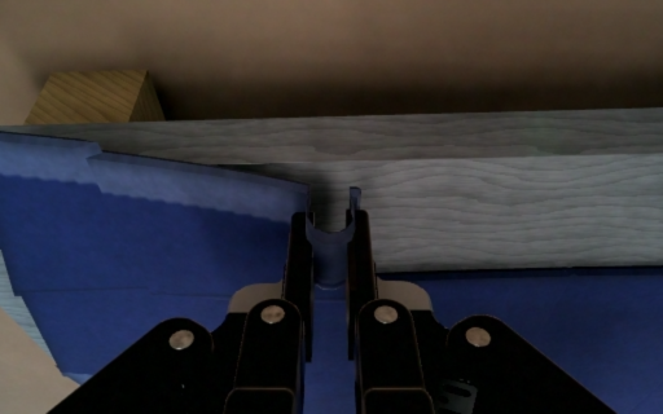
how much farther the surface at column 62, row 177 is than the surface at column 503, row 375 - 0.052 m
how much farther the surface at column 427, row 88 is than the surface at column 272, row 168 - 0.072 m
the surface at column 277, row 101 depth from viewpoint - 0.235 m
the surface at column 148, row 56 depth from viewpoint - 0.218 m
